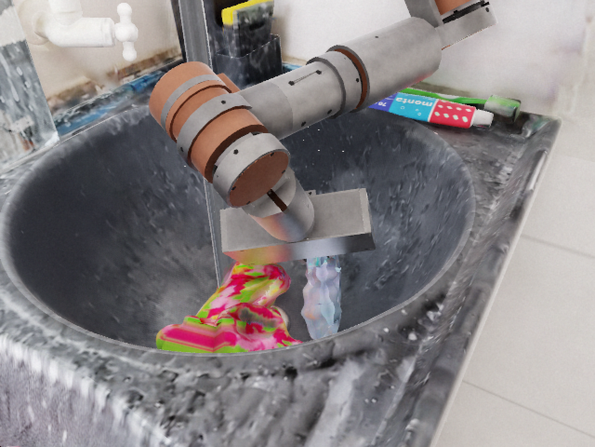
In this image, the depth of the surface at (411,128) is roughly 623 millimeters.
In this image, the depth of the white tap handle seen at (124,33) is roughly 531 millimeters.
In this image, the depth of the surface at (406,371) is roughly 340 millimeters.
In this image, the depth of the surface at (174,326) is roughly 529 millimeters.
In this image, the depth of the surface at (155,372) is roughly 334 millimeters.
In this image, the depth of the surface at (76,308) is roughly 527 millimeters.
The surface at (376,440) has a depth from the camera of 302 millimeters.
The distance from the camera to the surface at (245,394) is 322 millimeters.
